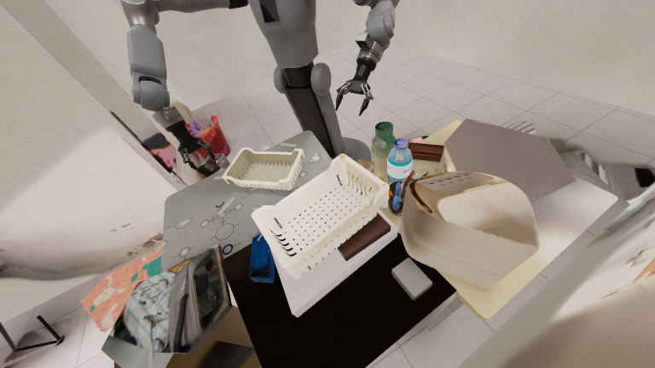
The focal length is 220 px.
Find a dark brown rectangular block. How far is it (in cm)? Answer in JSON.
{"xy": [381, 226], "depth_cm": 59.4}
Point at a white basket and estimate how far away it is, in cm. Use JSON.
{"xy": [316, 225], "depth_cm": 58.8}
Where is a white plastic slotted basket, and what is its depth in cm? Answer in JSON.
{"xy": [298, 153], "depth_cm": 92.2}
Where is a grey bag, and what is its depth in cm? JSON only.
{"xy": [181, 301], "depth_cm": 64.0}
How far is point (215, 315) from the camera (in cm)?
59.8
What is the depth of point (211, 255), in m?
0.724
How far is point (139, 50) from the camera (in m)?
0.713
